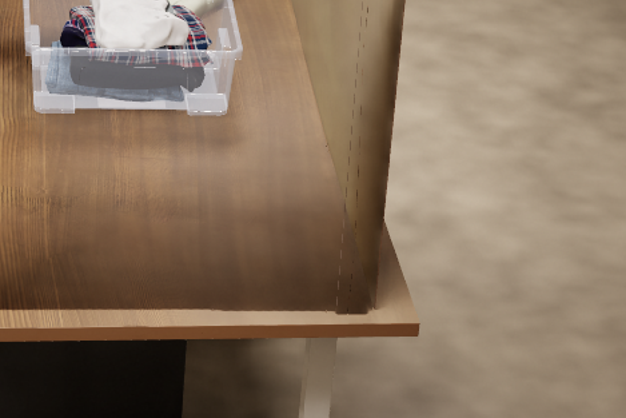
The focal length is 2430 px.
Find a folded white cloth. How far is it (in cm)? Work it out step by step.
Location: (118, 22)
Edges: (94, 15), (177, 15)
Span in the image = 177 − 94 = 83 px
True span ≈ 14.9 cm
Distance from the camera = focal length × true span / span in the image = 2430 × 14.9 / 83 = 436.2 cm
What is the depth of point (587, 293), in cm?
535.4
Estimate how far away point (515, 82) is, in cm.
623.5
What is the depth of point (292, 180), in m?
4.211
